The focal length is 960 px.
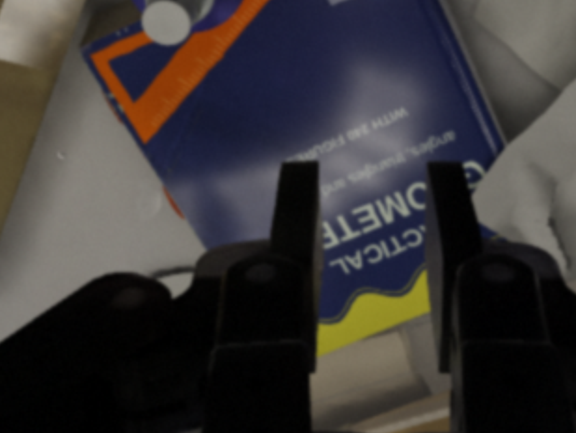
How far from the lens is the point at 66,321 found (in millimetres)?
134

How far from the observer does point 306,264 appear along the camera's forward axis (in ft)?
0.492

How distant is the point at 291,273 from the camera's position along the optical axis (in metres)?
0.142

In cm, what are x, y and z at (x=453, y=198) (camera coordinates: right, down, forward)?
(2.9, -0.3, 16.6)

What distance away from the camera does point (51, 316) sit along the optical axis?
0.443ft

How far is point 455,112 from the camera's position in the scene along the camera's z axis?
0.523 metres

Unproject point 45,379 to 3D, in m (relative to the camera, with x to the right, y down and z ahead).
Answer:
(-0.029, 0.019, 0.124)

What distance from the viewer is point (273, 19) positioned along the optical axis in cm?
49.7

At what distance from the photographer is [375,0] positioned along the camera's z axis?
491mm

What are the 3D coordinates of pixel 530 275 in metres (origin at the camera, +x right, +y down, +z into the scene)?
(0.035, 0.008, 0.139)

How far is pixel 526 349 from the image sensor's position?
11.7 centimetres

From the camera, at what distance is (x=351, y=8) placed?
1.617 feet
